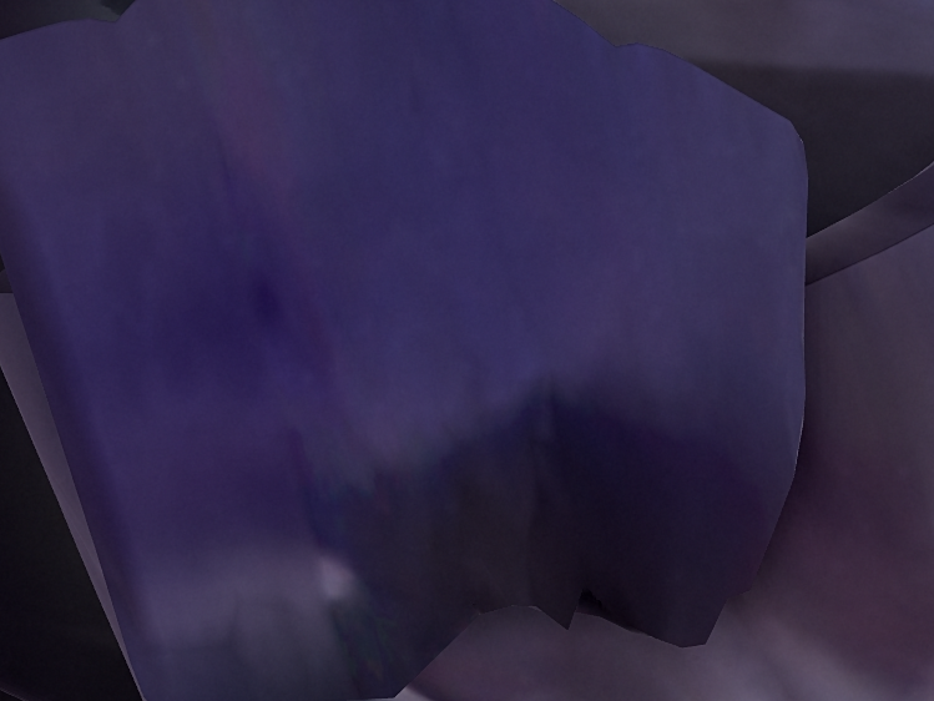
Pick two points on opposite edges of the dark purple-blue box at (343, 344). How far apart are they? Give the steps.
Actual size ≈ 11.3 cm
Opposite edges: (35, 360), (804, 321)
Size in the image = sqrt((804 - 35)^2 + (360 - 321)^2) = 770 px
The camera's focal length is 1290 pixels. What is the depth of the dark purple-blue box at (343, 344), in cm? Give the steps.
Distance from the camera = focal length * actual size / size in the image = 1290 * 11.3 / 770 = 18.9 cm
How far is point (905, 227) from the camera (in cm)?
21.0
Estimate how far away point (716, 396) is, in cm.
19.0
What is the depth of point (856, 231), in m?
0.217
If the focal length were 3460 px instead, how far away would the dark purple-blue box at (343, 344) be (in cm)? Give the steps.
Distance from the camera = focal length * actual size / size in the image = 3460 * 11.3 / 770 = 50.8 cm
